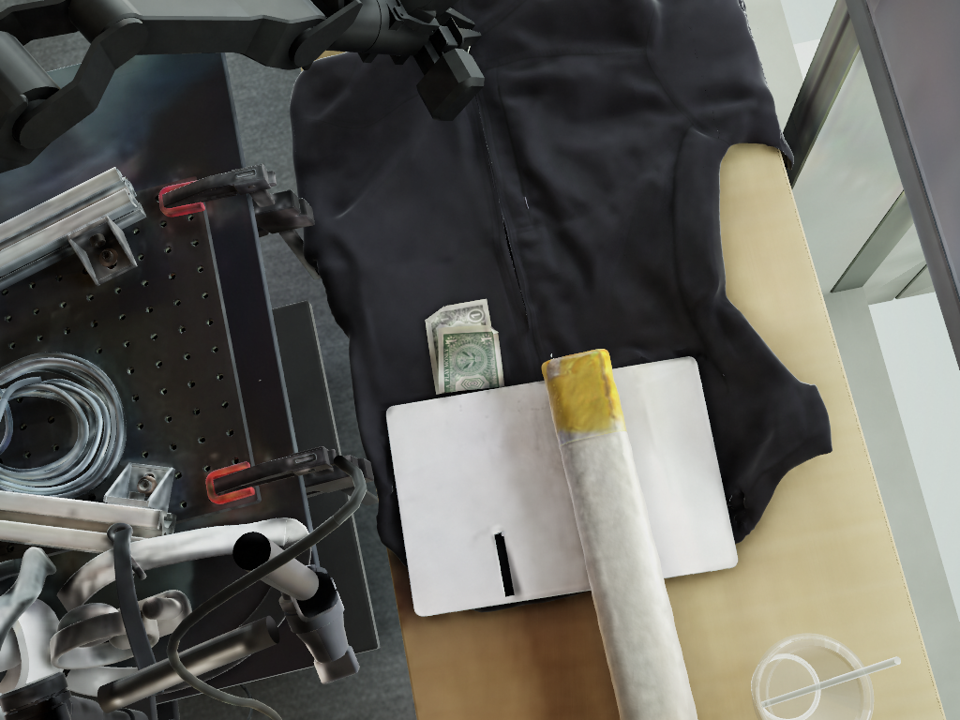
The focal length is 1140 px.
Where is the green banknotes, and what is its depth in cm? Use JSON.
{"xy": [450, 330], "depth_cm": 109.5}
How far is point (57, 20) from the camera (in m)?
0.811
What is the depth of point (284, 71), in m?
1.994
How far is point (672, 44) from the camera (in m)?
1.153
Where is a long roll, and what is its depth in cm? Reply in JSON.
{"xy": [597, 413], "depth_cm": 101.1}
